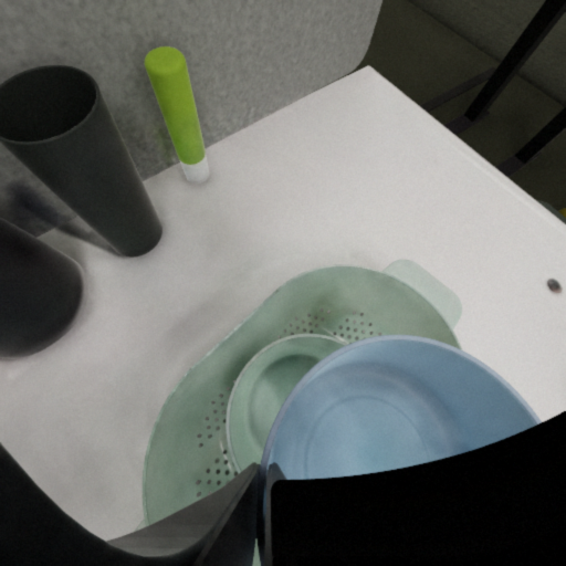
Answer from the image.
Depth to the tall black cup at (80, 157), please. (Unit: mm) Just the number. 207
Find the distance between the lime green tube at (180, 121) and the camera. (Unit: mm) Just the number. 303
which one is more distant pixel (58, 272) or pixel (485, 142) pixel (485, 142)
